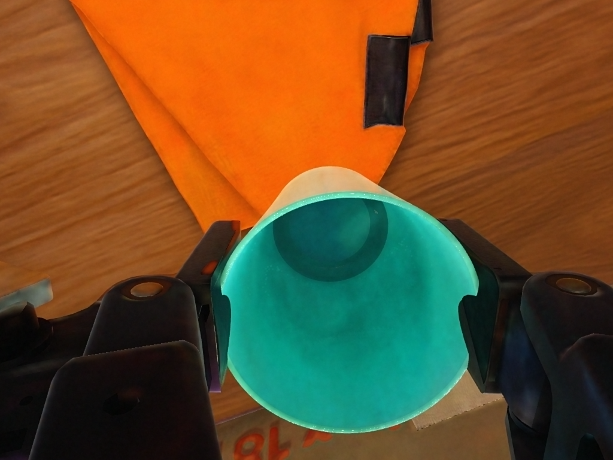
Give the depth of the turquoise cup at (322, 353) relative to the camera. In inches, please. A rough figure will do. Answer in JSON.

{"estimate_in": 4}

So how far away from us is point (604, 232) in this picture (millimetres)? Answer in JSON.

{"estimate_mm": 234}

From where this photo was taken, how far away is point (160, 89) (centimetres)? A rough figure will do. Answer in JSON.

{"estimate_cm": 19}

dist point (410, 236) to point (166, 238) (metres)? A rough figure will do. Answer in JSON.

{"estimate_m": 0.16}

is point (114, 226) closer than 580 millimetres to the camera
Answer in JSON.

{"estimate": true}

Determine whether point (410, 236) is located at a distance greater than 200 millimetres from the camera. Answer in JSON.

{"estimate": false}

